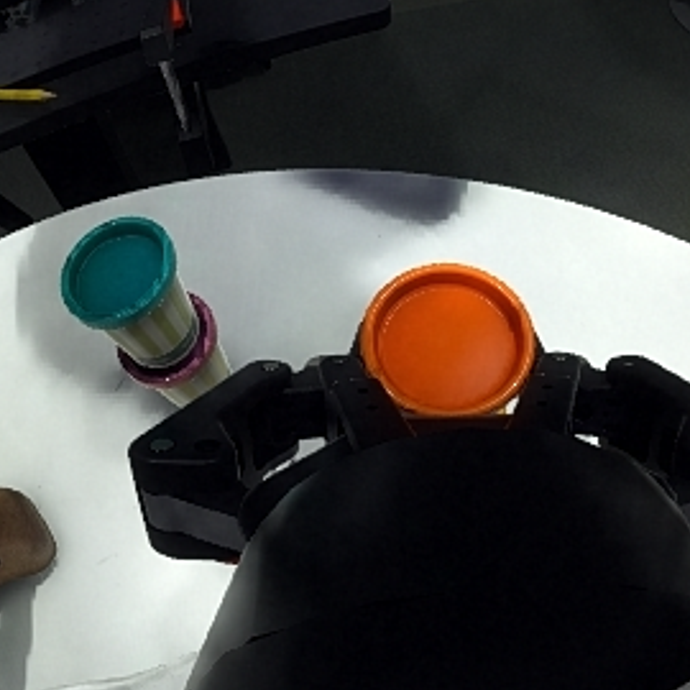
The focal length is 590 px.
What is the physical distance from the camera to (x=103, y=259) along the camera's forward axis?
232mm

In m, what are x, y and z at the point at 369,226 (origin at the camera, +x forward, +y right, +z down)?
(0.356, 0.015, -0.073)

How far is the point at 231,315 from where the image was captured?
1.111ft

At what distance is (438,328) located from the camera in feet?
0.58

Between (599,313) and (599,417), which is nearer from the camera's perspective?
(599,417)

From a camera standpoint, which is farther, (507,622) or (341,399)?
(341,399)

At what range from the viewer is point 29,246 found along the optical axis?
38.4cm

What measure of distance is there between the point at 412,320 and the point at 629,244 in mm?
219

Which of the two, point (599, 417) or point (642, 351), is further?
point (642, 351)

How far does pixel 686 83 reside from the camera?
1367 mm

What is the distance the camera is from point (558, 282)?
0.32 meters

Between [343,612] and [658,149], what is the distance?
153.0cm

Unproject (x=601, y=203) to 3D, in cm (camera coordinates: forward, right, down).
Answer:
(121.3, 58.2, -31.0)

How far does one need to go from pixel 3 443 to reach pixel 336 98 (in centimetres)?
135.8

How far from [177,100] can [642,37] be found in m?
1.70

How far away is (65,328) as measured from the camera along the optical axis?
348mm

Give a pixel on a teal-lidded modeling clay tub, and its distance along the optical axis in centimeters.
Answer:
(180, 325), 24.5 centimeters

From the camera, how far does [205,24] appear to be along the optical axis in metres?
0.41
